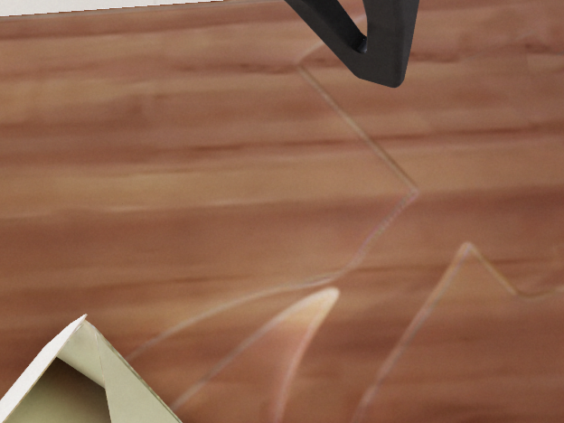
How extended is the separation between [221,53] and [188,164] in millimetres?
52

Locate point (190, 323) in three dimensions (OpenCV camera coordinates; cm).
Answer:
(-3.2, 3.9, 44.8)

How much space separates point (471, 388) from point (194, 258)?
10.7 cm

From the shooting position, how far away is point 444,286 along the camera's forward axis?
44.9cm

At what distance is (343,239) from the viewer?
0.461 meters

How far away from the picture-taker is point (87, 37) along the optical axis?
1.687 feet

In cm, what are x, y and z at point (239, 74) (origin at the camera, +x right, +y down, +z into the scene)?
(-1.7, -5.4, 50.0)

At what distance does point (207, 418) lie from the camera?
43.0 centimetres

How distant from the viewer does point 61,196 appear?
477 mm

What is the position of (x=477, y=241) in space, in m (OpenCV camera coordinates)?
(0.069, 0.011, 0.457)

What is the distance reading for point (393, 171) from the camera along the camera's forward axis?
1.555 feet

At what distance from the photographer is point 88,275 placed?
18.09 inches

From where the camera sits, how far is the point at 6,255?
1.527 ft

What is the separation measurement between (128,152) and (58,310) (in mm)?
69

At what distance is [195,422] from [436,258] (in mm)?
102

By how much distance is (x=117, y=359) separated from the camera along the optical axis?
38.4cm
